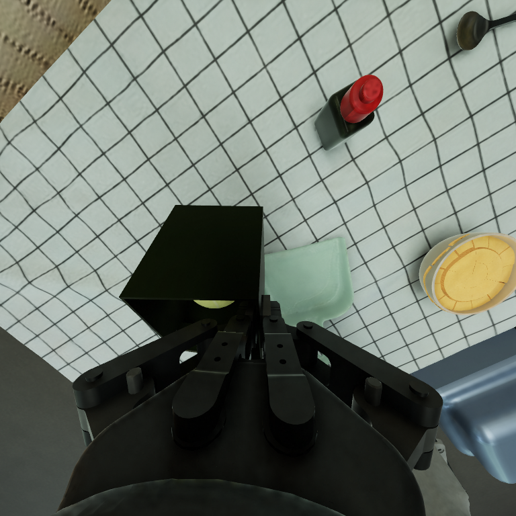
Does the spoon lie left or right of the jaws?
right

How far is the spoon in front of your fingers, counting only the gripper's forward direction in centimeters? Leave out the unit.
14

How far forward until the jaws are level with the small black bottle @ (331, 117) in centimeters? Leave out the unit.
9

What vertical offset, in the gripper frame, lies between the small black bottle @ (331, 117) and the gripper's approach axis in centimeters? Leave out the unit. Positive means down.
-17

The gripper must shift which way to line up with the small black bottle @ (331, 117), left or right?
right

